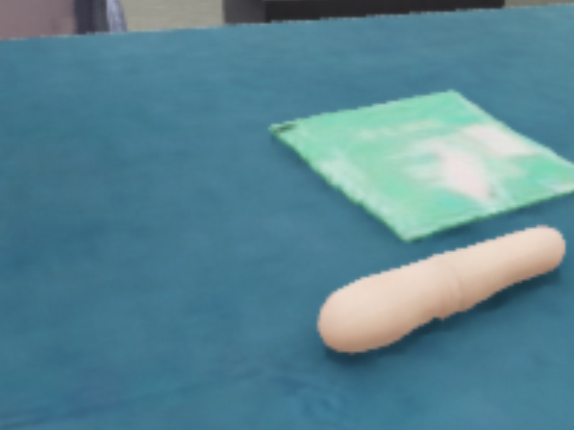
Question: what is distance of point [431, 113] to the camera
Answer in a sentence.
Answer: From the lens, point [431, 113] is about 16 inches away.

Question: Given the green flat packet @ [442, 160] and the peach rounded cylinder @ [509, 255], return the one farther from the camera. Answer in a sentence.
Answer: In this photo, of the green flat packet @ [442, 160] and the peach rounded cylinder @ [509, 255], the more distant one is the green flat packet.

Question: Tell me the distance between the camera and point [364, 304]. Answer in a sentence.
Answer: Relative to the camera, point [364, 304] sits at a depth of 11 inches.

Question: In this image, is point [491, 261] over 4.8 inches away from the camera? (Y/N)
Answer: Y.

